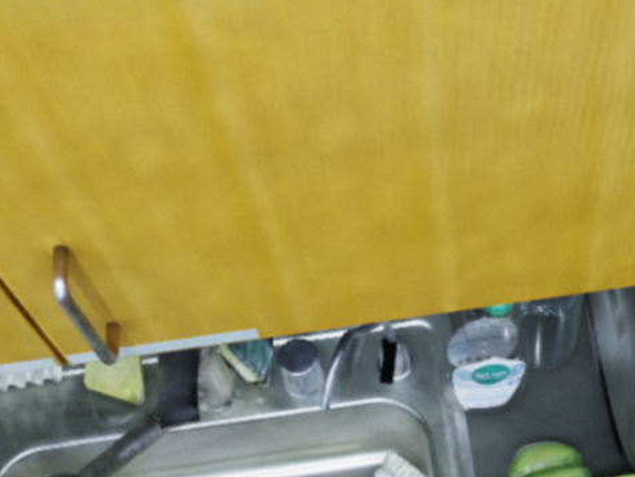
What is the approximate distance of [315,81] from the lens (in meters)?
0.543

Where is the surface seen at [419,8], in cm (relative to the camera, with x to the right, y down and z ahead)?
(4.5, -10.1, 50.6)

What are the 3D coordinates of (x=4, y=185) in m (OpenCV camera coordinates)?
(-0.159, -0.027, 0.596)

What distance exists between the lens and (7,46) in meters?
0.508

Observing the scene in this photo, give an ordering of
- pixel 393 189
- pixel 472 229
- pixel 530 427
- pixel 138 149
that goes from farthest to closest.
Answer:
pixel 530 427
pixel 472 229
pixel 393 189
pixel 138 149

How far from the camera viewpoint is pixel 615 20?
1.712 ft

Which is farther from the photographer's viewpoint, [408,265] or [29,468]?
[29,468]

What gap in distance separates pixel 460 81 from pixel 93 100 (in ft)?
0.568

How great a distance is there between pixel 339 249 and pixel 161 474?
29.41 inches

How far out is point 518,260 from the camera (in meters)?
0.705

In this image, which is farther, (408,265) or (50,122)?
(408,265)

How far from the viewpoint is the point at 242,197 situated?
2.042 ft

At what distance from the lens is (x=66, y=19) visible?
49.6cm

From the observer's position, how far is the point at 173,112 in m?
0.556

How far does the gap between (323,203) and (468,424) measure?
2.081 ft

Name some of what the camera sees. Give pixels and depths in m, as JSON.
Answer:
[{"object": "dish soap bottle", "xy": [485, 342], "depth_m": 1.055}]

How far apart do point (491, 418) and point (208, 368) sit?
303mm

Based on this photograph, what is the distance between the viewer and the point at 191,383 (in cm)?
107.5
